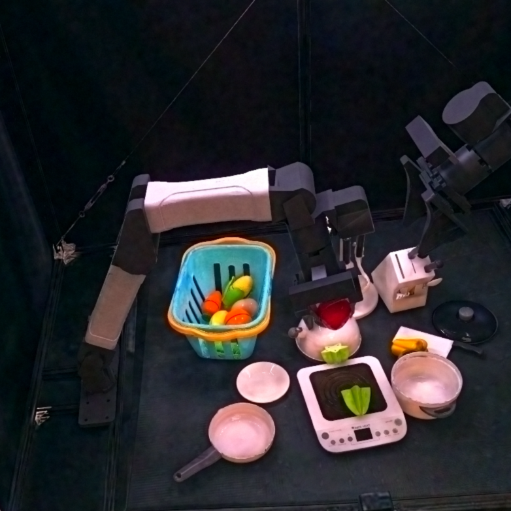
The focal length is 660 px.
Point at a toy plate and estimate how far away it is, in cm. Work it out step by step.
Position in the image: (270, 375)
Opposite edges: (236, 382), (289, 382)
Size in the image = 289 − 236 = 53 px
Real size ≈ 9.9 cm
Distance = focal length × real size / size in the image = 660 × 9.9 / 53 = 123.3 cm
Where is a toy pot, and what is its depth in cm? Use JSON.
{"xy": [428, 377], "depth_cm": 120.2}
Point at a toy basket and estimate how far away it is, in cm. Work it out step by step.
Position in the image: (223, 249)
Opposite edges: (174, 292), (270, 302)
Size in the image = √((270 − 174)² + (302 − 292)²) = 97 px
Real size ≈ 18.6 cm
Distance = focal length × real size / size in the image = 660 × 18.6 / 97 = 126.6 cm
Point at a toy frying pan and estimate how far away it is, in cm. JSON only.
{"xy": [232, 427], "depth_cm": 118.8}
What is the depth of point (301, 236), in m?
0.973
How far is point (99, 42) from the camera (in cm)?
128.2
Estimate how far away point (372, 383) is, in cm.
117.6
